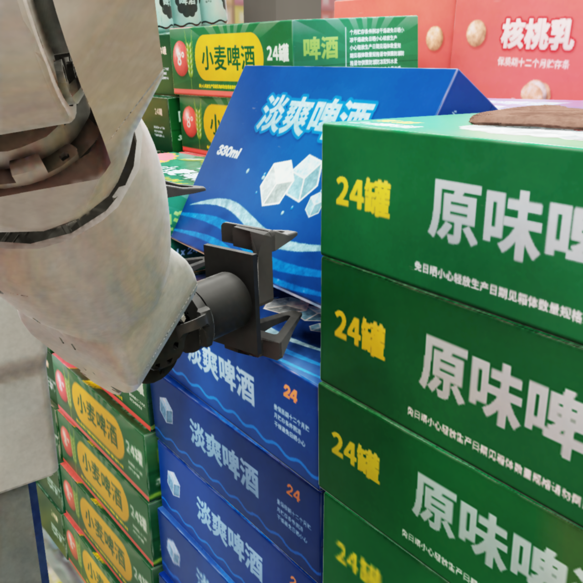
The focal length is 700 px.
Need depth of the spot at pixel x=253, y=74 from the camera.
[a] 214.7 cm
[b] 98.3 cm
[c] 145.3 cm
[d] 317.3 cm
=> b
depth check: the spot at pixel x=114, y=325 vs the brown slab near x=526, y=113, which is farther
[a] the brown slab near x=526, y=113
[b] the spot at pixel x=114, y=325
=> a
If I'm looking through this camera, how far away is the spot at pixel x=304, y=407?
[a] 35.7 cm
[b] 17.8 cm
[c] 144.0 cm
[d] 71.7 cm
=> d
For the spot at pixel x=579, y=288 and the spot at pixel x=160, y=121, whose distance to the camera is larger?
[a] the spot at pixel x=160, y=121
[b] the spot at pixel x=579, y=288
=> a
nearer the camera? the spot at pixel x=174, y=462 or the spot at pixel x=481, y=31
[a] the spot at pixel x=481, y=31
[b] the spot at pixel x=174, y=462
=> b
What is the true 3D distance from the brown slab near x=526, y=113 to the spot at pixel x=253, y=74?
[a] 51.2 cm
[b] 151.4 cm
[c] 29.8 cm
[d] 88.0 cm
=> a
